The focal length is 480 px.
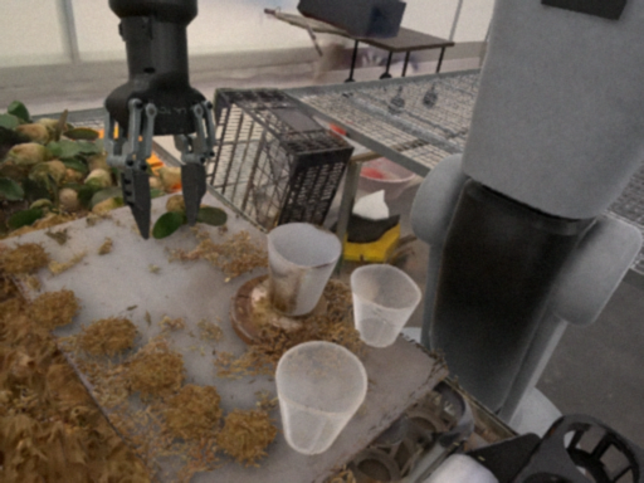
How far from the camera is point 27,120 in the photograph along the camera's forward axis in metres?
1.010

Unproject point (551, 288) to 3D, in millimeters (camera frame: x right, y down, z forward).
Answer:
(296, 61, 612)

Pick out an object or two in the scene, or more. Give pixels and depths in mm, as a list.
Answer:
- black plastic crate (305, 146): 1309 mm
- clear plastic cup (307, 379): 446 mm
- black seedling tray (557, 462): 460 mm

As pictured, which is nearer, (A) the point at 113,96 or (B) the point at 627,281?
(A) the point at 113,96

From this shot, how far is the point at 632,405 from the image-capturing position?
1.451m

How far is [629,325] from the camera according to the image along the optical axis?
178.2 cm

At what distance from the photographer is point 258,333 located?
51.4 cm

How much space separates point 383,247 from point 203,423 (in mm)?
1401

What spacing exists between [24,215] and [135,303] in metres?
0.312

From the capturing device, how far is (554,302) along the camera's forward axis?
589 millimetres

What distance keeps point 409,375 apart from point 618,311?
1706 mm

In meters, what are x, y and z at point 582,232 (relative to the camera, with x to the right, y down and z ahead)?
(0.314, -0.011, 0.571)

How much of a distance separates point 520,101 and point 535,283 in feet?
0.739

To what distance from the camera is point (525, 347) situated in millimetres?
726

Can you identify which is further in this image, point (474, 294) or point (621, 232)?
point (474, 294)

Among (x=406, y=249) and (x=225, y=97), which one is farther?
(x=406, y=249)

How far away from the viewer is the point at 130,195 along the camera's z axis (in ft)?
1.299

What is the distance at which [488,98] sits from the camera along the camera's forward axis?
20.54 inches
